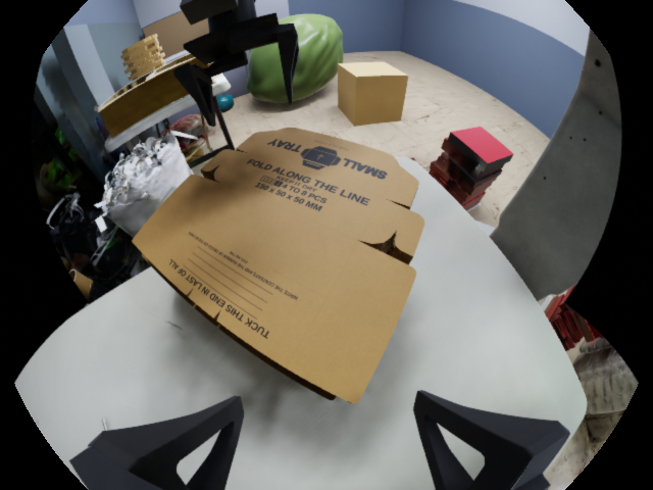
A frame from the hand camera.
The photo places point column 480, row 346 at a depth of 23.2 centimetres.
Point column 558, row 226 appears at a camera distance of 22.5 centimetres.
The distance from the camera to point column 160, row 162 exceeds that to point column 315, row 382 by 52.8 centimetres.
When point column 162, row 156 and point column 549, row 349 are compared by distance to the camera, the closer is point column 549, row 349.
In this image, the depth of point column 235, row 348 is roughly 24.7 centimetres.
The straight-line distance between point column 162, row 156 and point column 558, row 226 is 106.8 centimetres.
